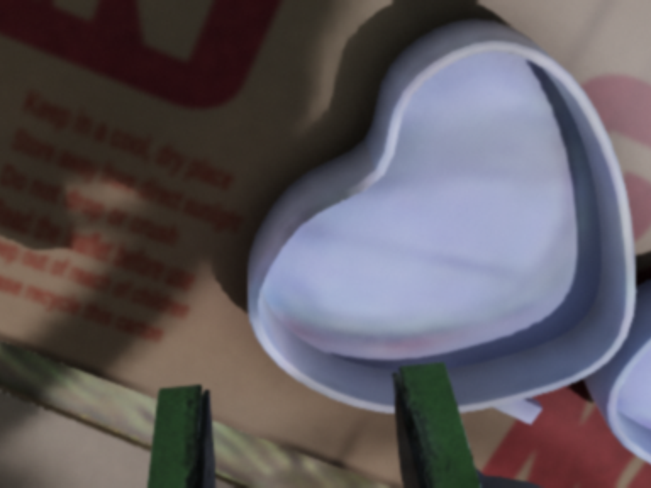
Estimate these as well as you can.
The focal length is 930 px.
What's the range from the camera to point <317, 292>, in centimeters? 21.1 centimeters
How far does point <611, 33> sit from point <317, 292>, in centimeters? 8.3 centimeters
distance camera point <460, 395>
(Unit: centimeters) 21.4 centimeters
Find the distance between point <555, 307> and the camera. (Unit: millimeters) 218 millimeters
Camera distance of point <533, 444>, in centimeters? 24.1 centimeters
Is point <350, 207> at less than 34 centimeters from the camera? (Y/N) Y
